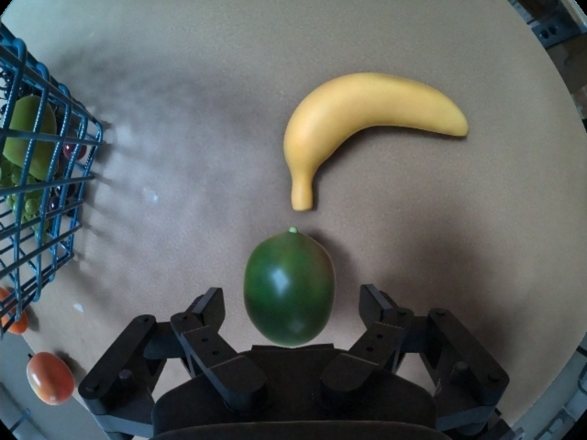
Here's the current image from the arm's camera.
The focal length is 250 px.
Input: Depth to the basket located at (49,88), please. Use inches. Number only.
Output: 2.9
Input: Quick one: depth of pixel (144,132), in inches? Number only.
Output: 6.7
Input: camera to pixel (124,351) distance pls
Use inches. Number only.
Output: 2.6
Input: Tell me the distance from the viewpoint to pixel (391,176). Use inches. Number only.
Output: 7.0
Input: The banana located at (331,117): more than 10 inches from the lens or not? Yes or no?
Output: No
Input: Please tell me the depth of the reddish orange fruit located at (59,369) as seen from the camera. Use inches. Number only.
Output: 6.7
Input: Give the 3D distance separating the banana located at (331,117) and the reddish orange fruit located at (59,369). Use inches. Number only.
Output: 16.4
